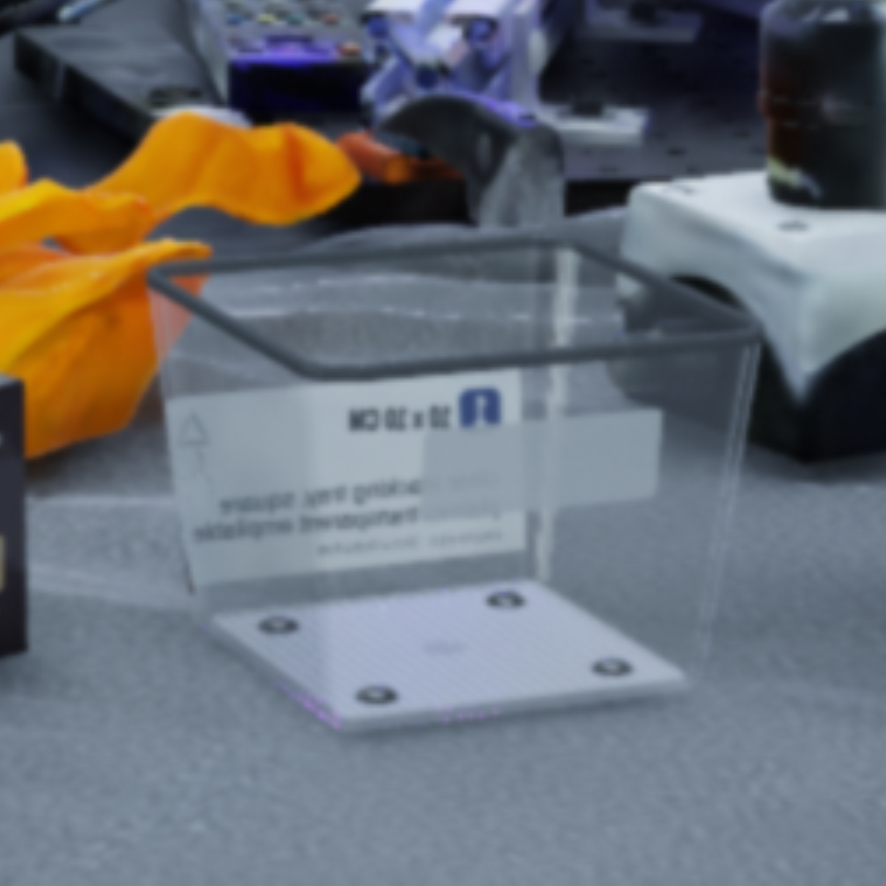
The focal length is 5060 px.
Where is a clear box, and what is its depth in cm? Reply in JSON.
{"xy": [337, 421], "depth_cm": 96.4}
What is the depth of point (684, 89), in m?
1.619
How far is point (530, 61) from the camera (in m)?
1.531
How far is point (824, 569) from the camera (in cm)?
111.8
